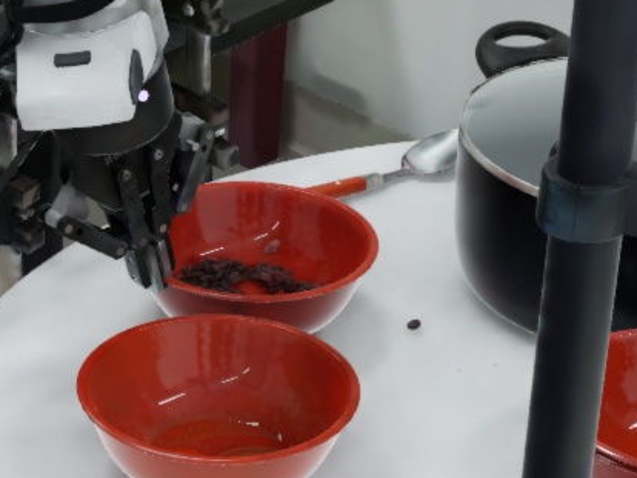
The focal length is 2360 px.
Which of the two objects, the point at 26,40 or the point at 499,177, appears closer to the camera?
the point at 26,40

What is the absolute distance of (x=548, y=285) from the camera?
89.9 centimetres

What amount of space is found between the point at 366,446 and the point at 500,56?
0.380 m

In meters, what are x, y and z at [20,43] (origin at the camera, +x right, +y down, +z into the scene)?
(-0.166, -0.109, 1.317)

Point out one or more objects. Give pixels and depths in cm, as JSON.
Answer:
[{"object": "red handled spoon", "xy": [426, 156], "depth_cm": 175.7}]

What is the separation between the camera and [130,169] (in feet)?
4.587

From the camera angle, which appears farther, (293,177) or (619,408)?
(293,177)

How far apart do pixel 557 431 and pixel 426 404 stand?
21.13 inches

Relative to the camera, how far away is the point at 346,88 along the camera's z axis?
3.352 metres

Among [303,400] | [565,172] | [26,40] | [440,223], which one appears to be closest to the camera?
[565,172]

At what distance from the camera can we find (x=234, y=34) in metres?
1.751

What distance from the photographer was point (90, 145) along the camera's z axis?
1.366 m

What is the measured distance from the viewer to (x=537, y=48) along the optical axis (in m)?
1.686

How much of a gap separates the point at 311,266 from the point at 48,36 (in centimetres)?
32.6

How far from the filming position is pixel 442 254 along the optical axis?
64.25 inches

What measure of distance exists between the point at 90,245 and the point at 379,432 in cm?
20.8

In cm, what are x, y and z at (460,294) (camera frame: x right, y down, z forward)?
(9.5, 3.7, 158.3)

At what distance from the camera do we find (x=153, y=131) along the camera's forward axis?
1.372m
